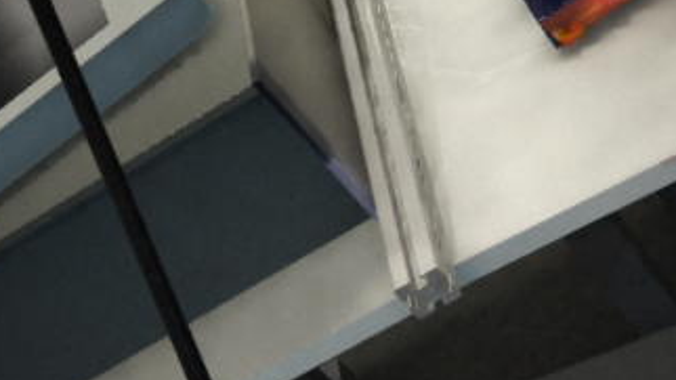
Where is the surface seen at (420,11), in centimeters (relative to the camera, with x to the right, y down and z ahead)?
(7.7, -16.6, 142.9)

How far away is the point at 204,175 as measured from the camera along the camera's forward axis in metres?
1.231

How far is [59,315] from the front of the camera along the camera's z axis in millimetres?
1307

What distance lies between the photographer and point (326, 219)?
1.279m

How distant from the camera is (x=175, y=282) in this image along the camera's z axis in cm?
130.1

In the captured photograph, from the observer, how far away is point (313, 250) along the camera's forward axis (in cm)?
129.9

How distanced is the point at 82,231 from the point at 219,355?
0.156 meters

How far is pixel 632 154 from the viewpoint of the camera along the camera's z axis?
1.163 metres

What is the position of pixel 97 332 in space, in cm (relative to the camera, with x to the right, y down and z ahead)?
(-20.5, 12.2, 132.6)

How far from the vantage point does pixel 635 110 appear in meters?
1.191

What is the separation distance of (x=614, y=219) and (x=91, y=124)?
0.515 metres

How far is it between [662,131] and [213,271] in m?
0.394

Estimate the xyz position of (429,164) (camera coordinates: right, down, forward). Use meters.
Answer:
(0.077, -0.021, 1.292)

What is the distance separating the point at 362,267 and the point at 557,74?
0.227m

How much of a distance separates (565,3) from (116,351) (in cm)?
48.7

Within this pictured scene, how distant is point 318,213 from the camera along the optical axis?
127.3 cm

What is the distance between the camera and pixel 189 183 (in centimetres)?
123.4
